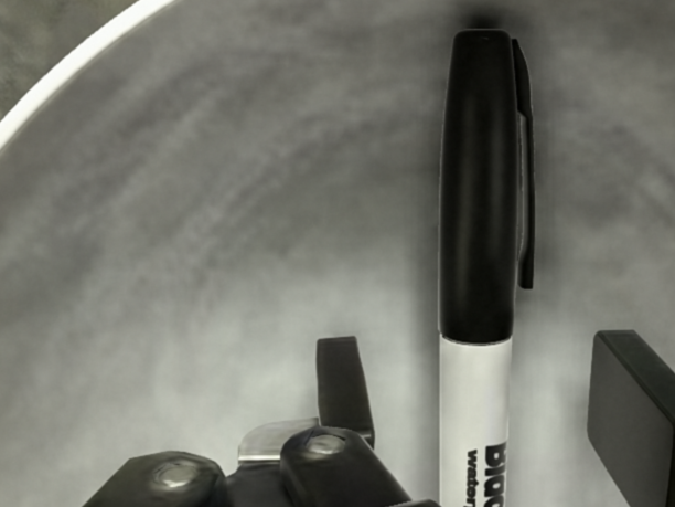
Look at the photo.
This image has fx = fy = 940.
| the surface at (453, 437) to the surface at (580, 500) dist | 50 mm |
| the surface at (227, 349) to the surface at (480, 349) dist | 52 mm |
| the surface at (287, 249) to the surface at (39, 91) dist | 79 mm |
